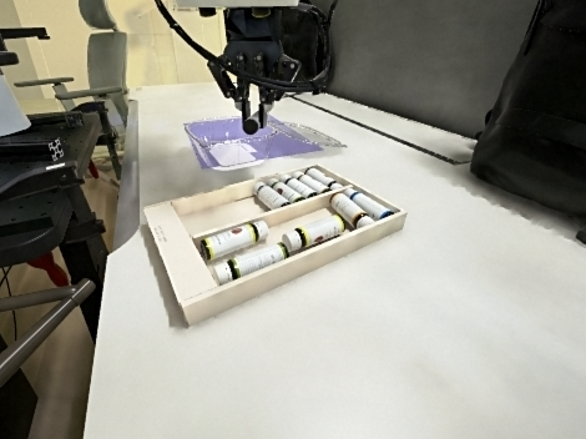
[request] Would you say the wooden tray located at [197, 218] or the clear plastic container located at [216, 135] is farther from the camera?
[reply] Comparing how far the wooden tray located at [197, 218] and the clear plastic container located at [216, 135] are from the camera, the farther is the clear plastic container.
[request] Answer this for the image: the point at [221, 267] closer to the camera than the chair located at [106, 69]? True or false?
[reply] true
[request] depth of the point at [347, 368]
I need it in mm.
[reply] The distance between the lens and the point at [347, 368] is 251mm.
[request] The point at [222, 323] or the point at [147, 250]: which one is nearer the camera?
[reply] Of the point at [222, 323] and the point at [147, 250], the camera is closer to the point at [222, 323].
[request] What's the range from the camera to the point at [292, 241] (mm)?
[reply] The depth at the point at [292, 241] is 339mm.
